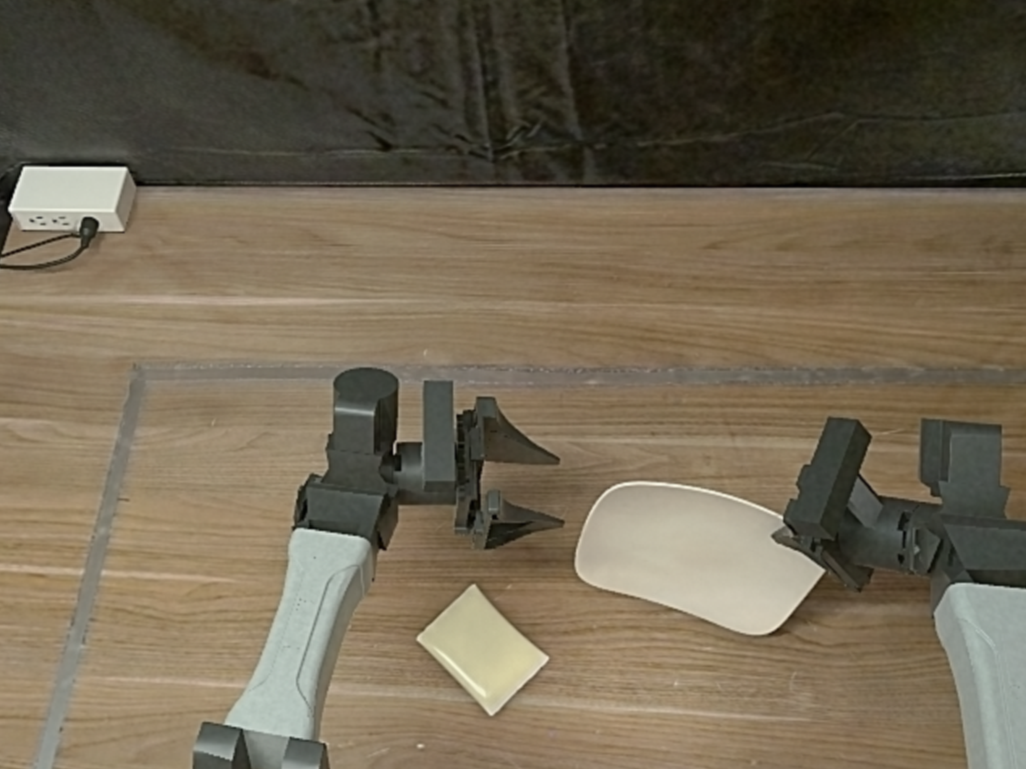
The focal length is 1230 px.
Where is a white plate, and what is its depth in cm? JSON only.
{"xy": [628, 541], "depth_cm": 116.9}
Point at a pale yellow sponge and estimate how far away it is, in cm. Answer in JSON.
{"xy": [492, 661], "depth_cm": 119.6}
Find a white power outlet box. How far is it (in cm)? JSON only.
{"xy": [88, 191], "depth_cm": 153.7}
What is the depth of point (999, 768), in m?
0.739
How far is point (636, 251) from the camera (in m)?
1.462
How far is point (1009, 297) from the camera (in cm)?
137.8
